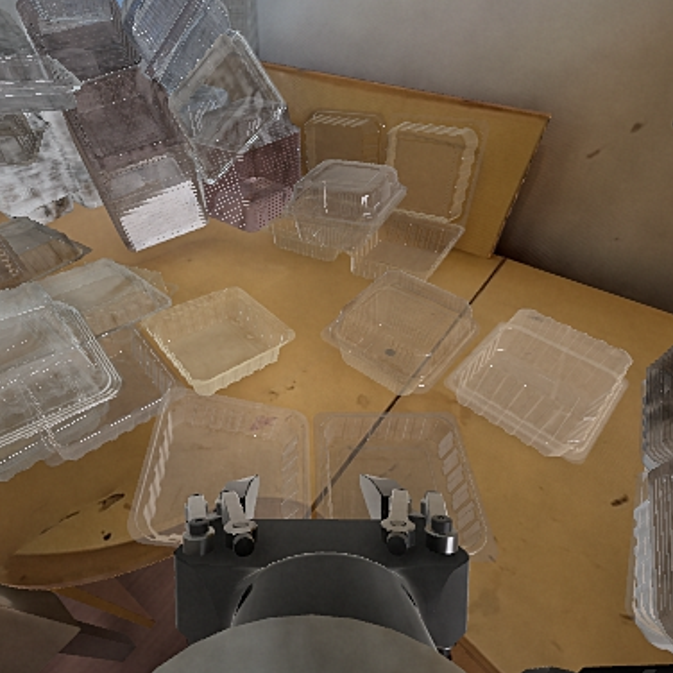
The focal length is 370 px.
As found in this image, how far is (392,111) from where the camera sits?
0.465 metres

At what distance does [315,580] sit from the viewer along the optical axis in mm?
72

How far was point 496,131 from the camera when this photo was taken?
0.423 m

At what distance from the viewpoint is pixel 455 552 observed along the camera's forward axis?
4.48 inches

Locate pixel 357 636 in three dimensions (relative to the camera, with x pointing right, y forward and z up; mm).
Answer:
(1, 40, -37)

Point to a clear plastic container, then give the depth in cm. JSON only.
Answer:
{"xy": [561, 394], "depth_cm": 27.2}

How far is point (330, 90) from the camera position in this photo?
490mm

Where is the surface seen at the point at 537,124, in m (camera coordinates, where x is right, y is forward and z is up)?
(0.166, 0.404, 0.178)

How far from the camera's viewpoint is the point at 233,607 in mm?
83

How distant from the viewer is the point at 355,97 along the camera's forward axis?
479mm

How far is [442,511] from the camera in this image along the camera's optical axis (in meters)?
0.130
